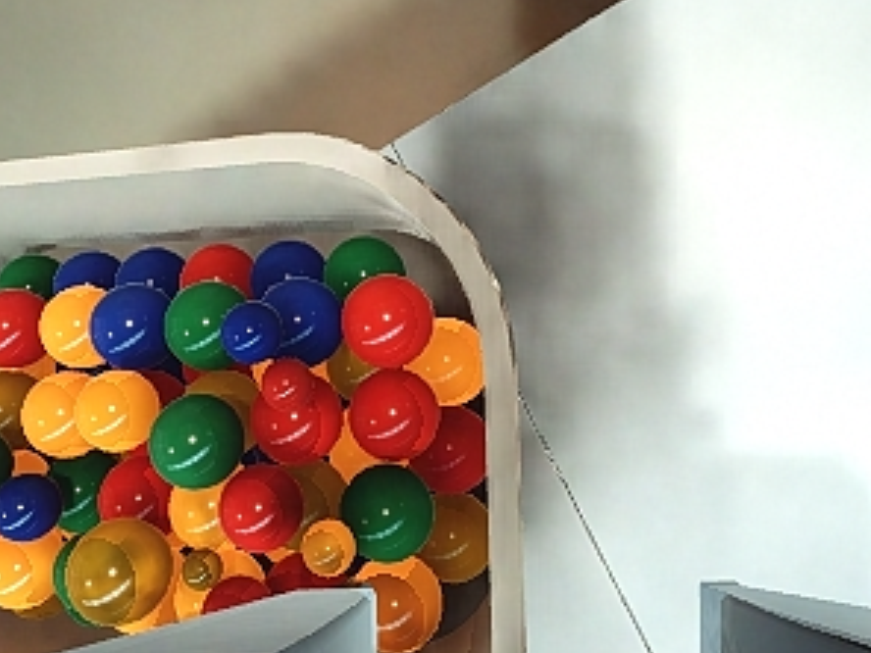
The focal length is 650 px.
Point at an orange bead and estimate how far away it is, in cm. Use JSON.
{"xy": [104, 425], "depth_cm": 12.1}
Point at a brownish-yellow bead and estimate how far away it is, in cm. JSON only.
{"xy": [128, 551], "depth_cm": 12.0}
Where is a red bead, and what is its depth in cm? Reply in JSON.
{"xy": [266, 525], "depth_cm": 11.3}
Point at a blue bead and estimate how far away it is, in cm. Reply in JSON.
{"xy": [13, 510], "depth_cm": 12.9}
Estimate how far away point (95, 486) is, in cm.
14.2
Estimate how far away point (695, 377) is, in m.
0.14
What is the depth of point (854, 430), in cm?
13.0
